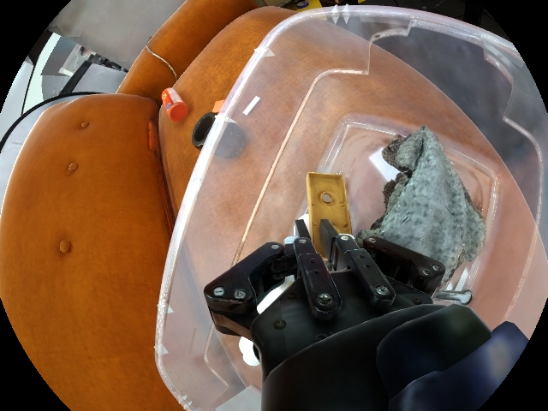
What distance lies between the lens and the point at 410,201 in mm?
121

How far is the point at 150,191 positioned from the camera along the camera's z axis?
1.171 feet

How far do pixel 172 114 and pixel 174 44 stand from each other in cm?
32.3

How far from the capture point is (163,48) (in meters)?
0.435

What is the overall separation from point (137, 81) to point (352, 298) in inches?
31.45

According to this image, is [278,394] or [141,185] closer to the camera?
[278,394]

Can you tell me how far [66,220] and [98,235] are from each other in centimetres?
8.2

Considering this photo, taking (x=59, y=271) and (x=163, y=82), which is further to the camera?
(x=163, y=82)

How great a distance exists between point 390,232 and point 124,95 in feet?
2.478

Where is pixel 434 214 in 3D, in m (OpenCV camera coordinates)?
(0.122, 0.007, 0.117)

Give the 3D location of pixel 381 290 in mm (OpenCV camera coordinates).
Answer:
(45, 35, 69)

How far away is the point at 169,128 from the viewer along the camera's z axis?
46.1cm

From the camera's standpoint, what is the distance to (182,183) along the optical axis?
38.4cm

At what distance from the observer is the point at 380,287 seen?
0.071 metres

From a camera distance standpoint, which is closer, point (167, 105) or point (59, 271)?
point (59, 271)

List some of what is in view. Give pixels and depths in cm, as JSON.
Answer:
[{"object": "orange bottle", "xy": [174, 102], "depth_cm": 38.2}]

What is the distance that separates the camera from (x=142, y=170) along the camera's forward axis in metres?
0.368

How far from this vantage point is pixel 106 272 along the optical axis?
213 millimetres
